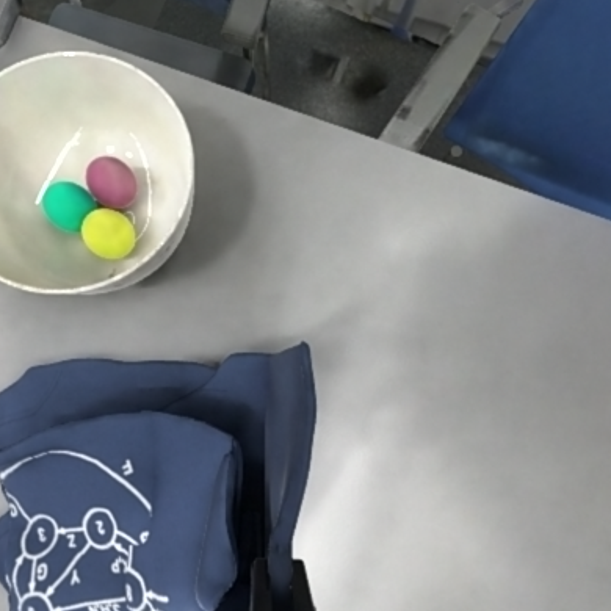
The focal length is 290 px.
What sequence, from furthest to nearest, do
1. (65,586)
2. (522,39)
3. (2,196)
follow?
(522,39), (2,196), (65,586)

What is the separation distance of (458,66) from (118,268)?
0.471 m

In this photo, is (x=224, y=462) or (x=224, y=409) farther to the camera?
(x=224, y=409)

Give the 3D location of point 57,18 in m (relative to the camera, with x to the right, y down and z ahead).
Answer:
(-0.551, -0.593, 0.617)

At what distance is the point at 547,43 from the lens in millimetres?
495

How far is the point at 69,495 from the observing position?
0.164m

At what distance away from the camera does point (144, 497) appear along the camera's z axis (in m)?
0.167

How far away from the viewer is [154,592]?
146mm

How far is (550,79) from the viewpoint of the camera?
1.704 ft

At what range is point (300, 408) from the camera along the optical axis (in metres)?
0.130

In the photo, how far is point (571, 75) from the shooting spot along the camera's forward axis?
51.1 cm

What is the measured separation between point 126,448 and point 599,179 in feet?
2.412

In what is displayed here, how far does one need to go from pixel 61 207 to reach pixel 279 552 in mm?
272

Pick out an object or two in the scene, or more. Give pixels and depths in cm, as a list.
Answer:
- yellow ball [97, 227]: 20.8 cm
- green ball [63, 213]: 20.9 cm
- pink ball [113, 191]: 22.4 cm

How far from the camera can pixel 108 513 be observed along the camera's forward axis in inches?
6.44

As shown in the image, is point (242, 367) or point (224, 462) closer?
point (224, 462)

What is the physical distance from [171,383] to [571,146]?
66.7 cm

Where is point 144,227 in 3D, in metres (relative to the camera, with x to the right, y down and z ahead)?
(-0.156, -0.065, 0.254)
